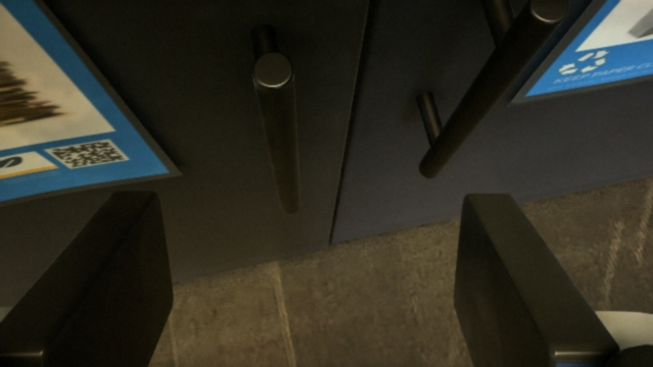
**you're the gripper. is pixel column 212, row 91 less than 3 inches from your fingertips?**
nope

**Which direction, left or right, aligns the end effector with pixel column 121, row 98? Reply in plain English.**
The answer is left.

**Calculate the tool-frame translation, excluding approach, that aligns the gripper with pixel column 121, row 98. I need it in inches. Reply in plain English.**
The alignment correction needed for pixel column 121, row 98 in the end effector's frame is 3.0 inches to the left and 0.4 inches down.

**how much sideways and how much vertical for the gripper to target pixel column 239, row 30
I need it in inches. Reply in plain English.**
It needs 1.1 inches to the left and 0.7 inches up.

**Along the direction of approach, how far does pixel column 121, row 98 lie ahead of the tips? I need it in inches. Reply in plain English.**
Pixel column 121, row 98: 5.1 inches.

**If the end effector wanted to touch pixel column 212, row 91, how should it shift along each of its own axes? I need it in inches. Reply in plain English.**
The hand-frame displacement from the fingertips to pixel column 212, row 91 is 1.7 inches to the left, 0.5 inches down and 5.6 inches forward.

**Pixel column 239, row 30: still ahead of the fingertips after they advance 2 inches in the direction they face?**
yep

